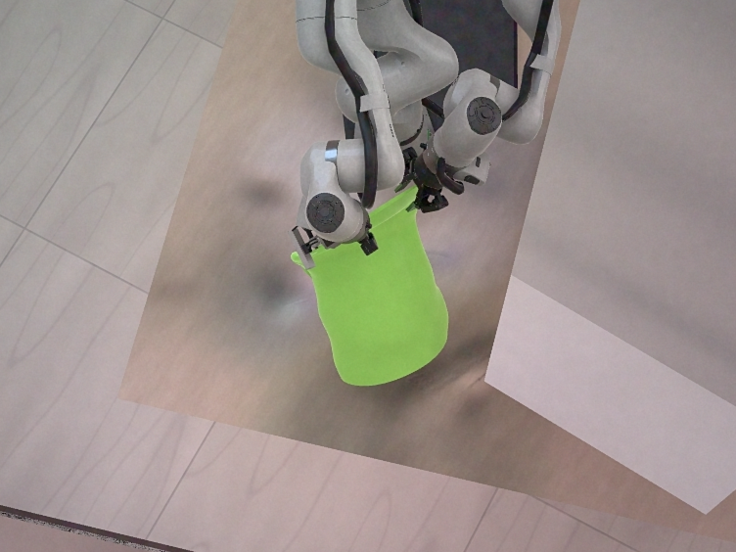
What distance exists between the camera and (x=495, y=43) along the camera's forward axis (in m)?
3.532

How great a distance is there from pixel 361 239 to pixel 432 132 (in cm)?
56.5

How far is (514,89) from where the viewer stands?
9.163 ft

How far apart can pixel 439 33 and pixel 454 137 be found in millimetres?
881

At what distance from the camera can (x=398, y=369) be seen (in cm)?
313.6

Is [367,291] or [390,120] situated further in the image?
[367,291]

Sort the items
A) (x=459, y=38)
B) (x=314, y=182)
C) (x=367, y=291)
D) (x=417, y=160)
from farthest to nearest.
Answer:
1. (x=459, y=38)
2. (x=367, y=291)
3. (x=417, y=160)
4. (x=314, y=182)

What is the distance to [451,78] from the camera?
3.013 metres

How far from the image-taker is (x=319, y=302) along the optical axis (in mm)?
3150

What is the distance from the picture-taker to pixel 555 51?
281.9cm

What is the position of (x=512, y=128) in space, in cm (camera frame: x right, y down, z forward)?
(26.6, -27.1, 278.2)

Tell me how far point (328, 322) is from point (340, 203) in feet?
1.869

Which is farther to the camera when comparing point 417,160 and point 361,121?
point 417,160

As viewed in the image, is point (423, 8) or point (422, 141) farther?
point (423, 8)

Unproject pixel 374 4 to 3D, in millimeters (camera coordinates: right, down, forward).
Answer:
(12, -514, 2862)

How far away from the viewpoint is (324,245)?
282.3 cm

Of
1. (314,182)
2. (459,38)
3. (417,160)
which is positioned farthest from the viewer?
(459,38)

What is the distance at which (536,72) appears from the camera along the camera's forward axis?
9.229 feet

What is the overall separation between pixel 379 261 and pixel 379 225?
79 millimetres

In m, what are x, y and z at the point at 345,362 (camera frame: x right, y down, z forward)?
(-0.048, 0.182, 3.168)

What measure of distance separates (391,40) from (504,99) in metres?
0.283

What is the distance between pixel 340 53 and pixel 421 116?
1.817 ft

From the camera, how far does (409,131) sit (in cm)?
314.8
